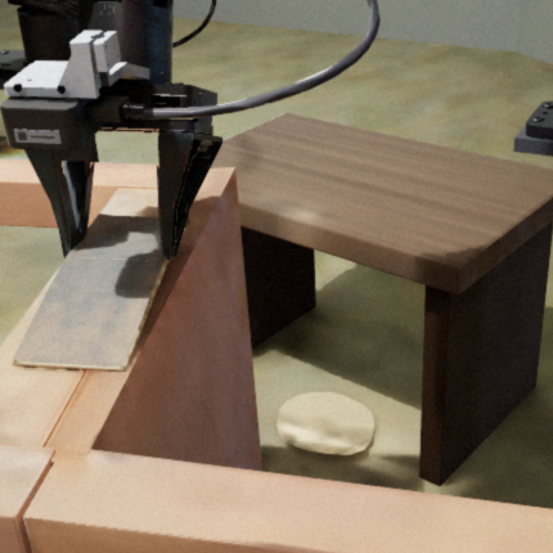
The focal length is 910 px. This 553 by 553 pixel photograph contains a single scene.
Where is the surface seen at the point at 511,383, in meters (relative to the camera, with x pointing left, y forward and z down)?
(-0.250, 0.967, 0.114)

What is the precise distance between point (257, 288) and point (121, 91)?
0.603 m

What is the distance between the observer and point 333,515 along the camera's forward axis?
0.380m

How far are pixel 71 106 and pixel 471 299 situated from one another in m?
0.477

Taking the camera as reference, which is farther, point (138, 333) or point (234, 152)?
point (234, 152)

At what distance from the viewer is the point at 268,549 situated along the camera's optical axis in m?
0.367

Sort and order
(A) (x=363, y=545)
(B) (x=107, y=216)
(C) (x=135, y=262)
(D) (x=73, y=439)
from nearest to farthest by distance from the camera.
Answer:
(A) (x=363, y=545) < (D) (x=73, y=439) < (C) (x=135, y=262) < (B) (x=107, y=216)

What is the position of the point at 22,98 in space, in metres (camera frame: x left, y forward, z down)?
(0.131, 0.469, -0.092)

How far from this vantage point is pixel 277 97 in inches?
18.10

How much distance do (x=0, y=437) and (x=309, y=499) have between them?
0.156 metres

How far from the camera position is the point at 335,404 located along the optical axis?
1.011 m

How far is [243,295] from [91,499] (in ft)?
1.230

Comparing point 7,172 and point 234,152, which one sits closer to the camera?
point 7,172

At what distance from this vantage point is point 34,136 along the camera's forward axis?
1.521 feet

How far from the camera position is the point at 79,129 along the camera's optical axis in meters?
0.462

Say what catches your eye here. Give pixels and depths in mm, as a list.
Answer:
- grey rectangular sheet [88,281]: 534 mm
- beige disc [351,431]: 965 mm
- brown wooden seat [489,369]: 909 mm

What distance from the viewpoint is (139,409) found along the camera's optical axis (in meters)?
0.493

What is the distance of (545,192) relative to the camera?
870mm
